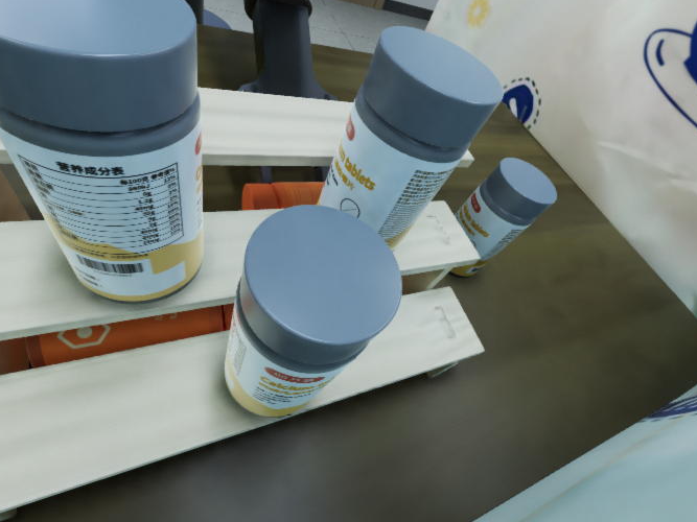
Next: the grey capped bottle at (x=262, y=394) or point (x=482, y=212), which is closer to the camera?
the grey capped bottle at (x=262, y=394)
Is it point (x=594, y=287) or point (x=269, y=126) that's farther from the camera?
point (x=594, y=287)
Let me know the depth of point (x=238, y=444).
20.3 centimeters
